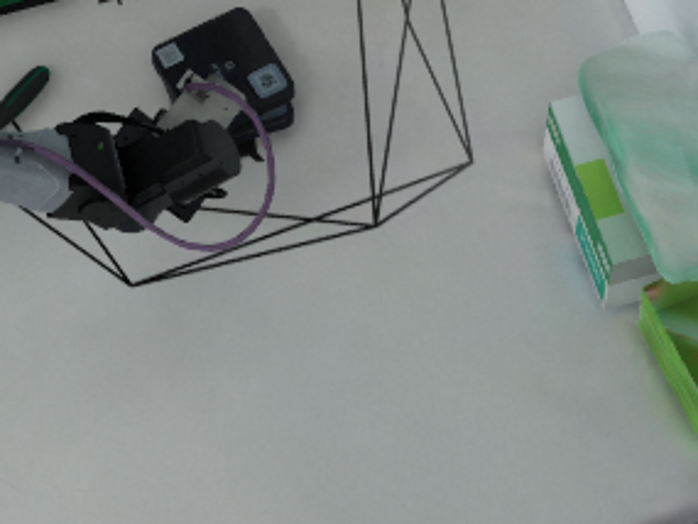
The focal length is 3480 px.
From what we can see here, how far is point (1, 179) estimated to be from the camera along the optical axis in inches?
118.24

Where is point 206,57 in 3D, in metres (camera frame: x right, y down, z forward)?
(-0.140, -0.201, 3.413)

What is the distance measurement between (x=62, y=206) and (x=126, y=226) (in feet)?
0.30

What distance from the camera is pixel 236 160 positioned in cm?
312.3

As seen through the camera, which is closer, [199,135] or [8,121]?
[199,135]

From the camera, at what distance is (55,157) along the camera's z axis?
302.0 cm

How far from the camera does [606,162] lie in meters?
3.30

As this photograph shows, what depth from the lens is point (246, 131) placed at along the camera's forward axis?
3402mm

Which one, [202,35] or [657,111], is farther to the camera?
[202,35]

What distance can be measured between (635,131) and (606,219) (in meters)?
0.11

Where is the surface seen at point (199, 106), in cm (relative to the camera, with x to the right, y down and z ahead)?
(-13.7, -14.3, 319.1)

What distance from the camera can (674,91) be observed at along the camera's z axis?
10.602 ft

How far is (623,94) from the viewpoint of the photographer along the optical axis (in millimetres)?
3236

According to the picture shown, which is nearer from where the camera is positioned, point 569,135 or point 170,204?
point 170,204

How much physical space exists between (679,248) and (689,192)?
0.173 feet

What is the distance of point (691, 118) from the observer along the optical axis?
3220 millimetres
